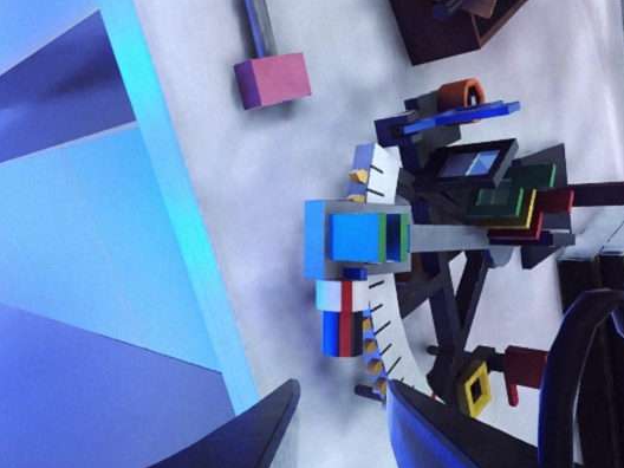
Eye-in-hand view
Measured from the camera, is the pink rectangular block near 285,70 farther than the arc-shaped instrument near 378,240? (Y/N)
Y
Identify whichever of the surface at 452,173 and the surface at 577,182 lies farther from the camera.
surface at 577,182
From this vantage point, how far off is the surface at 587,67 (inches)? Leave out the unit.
20.5
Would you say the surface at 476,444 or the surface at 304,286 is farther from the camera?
surface at 304,286
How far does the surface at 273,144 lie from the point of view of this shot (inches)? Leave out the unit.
9.1
